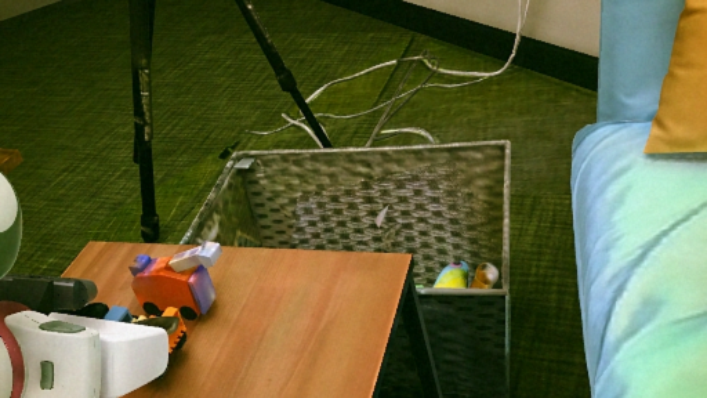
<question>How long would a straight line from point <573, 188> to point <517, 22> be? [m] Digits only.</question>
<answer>1.2</answer>
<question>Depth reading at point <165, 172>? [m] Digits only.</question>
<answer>2.1</answer>
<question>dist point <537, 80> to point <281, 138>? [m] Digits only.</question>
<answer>0.8</answer>
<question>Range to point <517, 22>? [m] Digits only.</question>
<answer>2.2</answer>
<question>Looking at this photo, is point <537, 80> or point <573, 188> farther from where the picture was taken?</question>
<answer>point <537, 80></answer>
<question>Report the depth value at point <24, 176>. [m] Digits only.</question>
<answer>2.2</answer>
